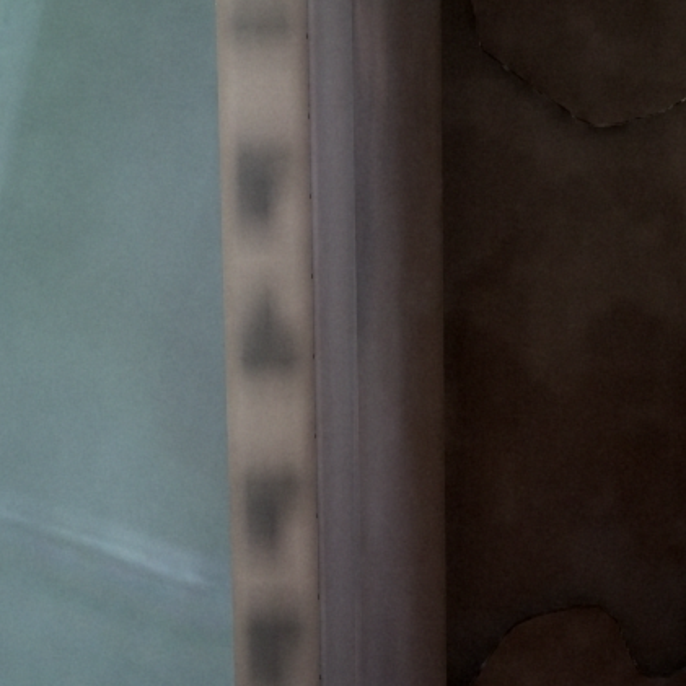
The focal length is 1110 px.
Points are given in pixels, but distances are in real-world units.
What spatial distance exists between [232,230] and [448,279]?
191mm

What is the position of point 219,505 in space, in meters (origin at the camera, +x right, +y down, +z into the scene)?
(-0.026, 0.035, 0.237)

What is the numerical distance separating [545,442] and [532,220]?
4.5 cm

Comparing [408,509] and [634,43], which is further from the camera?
[634,43]

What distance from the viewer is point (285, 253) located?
0.115 feet

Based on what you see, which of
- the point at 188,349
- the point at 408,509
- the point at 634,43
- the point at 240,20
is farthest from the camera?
the point at 188,349

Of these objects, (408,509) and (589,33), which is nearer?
(408,509)

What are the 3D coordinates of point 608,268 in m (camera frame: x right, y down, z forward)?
(0.053, -0.015, 0.220)

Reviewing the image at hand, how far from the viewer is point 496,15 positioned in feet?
0.713

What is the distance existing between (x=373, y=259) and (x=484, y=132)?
0.128m

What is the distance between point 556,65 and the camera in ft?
0.709

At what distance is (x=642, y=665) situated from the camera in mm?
222

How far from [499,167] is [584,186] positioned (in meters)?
0.017

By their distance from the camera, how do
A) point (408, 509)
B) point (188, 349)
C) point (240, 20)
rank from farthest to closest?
point (188, 349), point (408, 509), point (240, 20)

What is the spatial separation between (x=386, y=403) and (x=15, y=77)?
0.159 m

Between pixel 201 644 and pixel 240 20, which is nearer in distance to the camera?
pixel 240 20

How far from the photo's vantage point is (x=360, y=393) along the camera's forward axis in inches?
3.58

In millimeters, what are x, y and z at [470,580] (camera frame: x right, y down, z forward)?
(26, 49, 227)

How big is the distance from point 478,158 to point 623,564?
0.087m

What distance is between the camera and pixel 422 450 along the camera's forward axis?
163 millimetres

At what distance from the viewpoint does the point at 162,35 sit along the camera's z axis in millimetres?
233

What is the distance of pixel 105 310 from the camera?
0.781 feet

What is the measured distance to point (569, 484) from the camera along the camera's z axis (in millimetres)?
223
